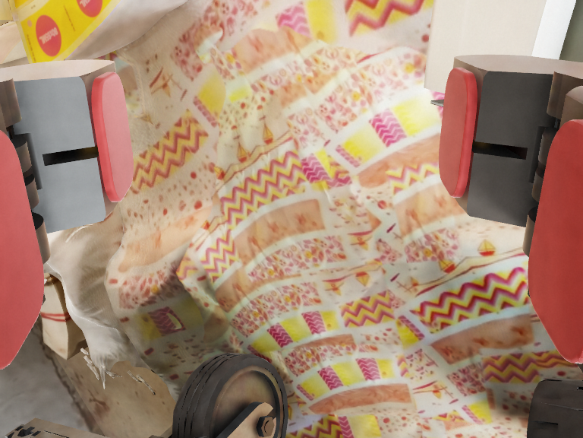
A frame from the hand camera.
[INFO] estimated depth of the spot at pixel 511,372: 16.8 inches
[INFO] deeper object, the spot at pixel 345,158 vs the spot at pixel 542,46: the spot at pixel 345,158
[INFO] camera range gap the spot at pixel 148,262 over the spot at pixel 410,218: 6.0 inches
[INFO] distance camera to the spot at pixel 360,157: 17.5 inches
[INFO] the spot at pixel 420,198 z distance from camera: 16.7 inches
